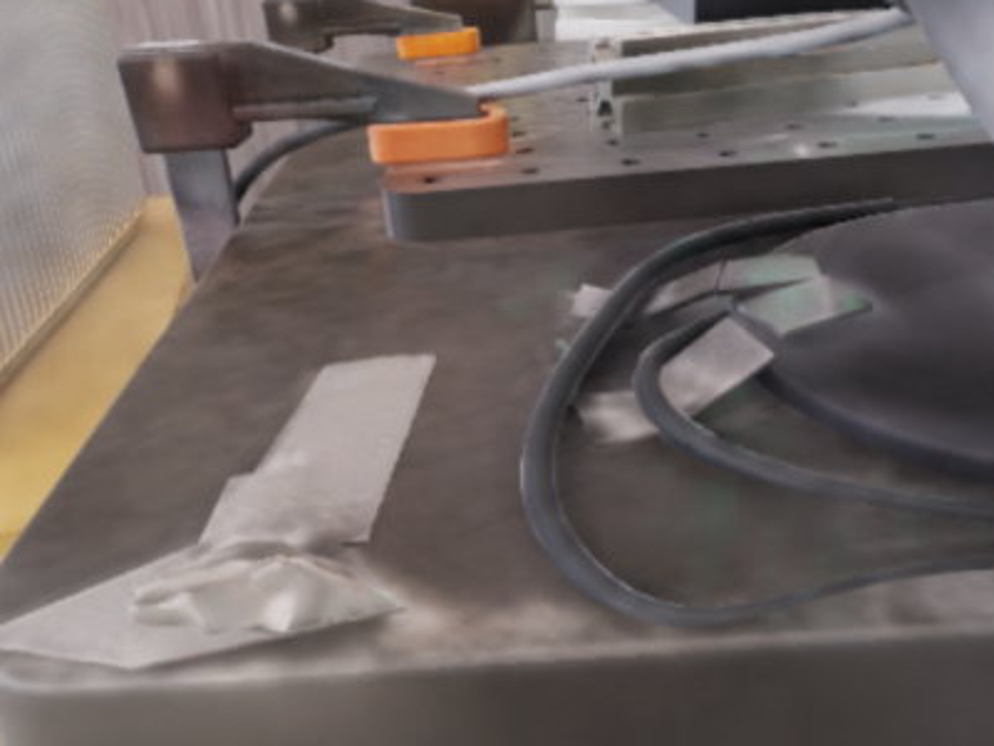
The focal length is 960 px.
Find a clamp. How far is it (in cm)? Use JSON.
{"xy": [368, 16], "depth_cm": 45.2}
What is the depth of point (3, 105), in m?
0.378
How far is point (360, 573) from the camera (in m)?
0.116
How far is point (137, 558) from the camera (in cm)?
12.4
